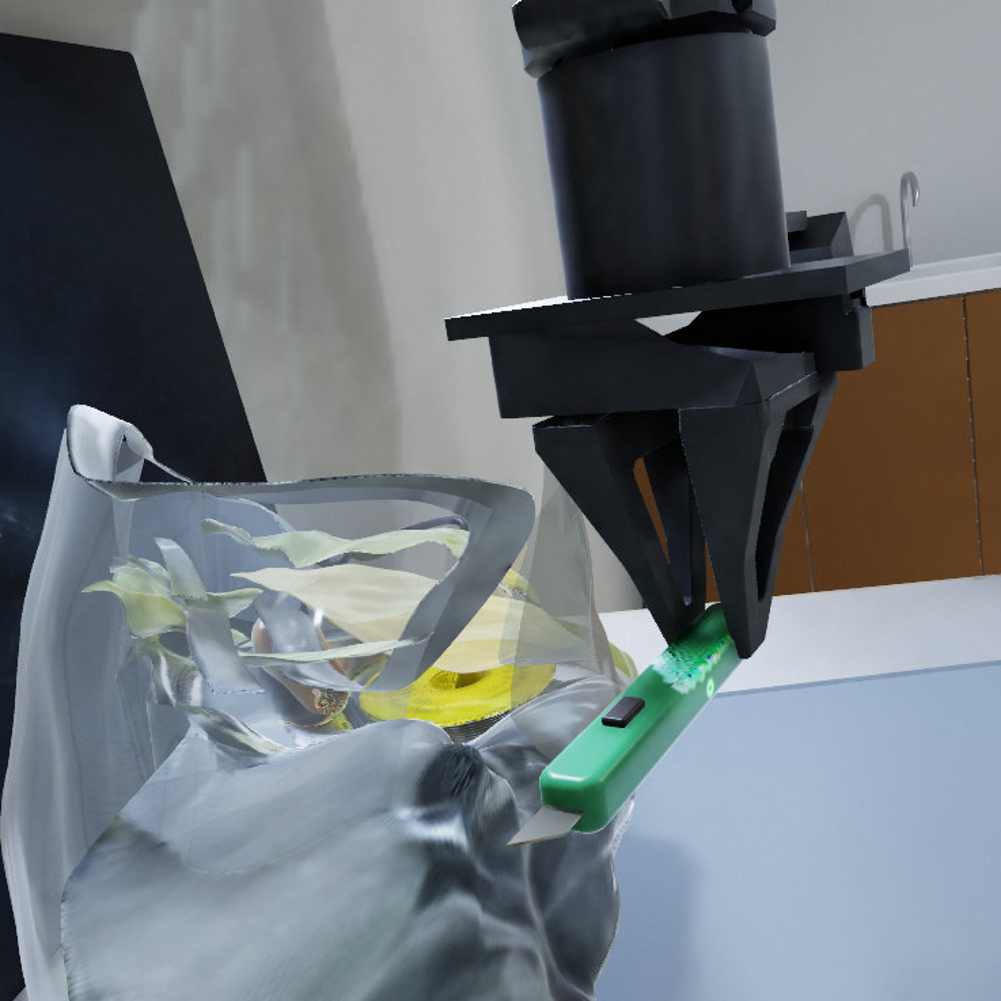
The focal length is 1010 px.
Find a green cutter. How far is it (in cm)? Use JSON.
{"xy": [591, 793], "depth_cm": 20.2}
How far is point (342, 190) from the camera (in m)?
0.919
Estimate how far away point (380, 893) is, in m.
0.240
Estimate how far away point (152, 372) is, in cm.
51.4
